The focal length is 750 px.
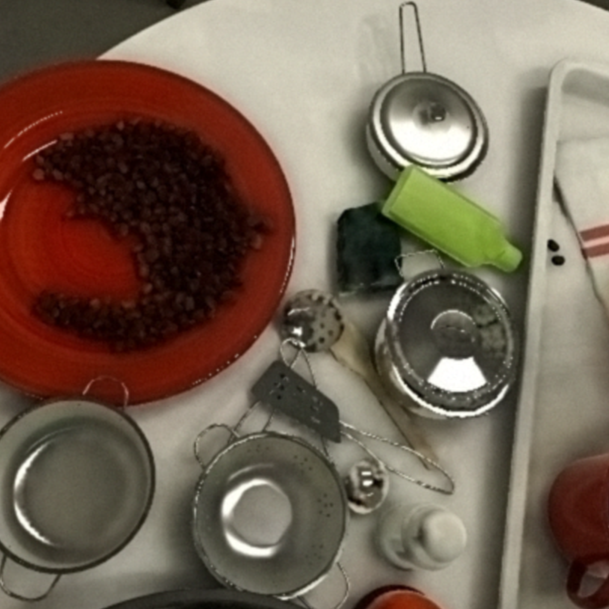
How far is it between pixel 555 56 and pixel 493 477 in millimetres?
382

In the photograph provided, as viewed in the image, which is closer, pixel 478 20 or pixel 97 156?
pixel 97 156

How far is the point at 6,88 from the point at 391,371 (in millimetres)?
339

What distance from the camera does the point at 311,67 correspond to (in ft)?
2.019

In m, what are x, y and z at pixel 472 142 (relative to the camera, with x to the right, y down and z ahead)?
(0.132, -0.129, 0.590)

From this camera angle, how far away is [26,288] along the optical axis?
1.677ft

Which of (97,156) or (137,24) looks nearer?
(97,156)

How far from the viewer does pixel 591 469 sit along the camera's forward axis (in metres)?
0.506

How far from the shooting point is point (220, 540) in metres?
0.483

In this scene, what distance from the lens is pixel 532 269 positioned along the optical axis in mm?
568

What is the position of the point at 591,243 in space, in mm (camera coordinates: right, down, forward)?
(232, -51, 612)

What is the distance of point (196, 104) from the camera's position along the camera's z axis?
55.8 cm

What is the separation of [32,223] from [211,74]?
18.7cm

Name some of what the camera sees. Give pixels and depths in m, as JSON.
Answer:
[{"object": "steel pot", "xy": [83, 452], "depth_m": 0.490}]

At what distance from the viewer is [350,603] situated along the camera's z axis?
0.501m

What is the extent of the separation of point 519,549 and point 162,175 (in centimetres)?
35.9

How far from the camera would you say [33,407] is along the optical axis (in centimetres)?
42.7

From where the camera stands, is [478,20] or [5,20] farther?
[5,20]
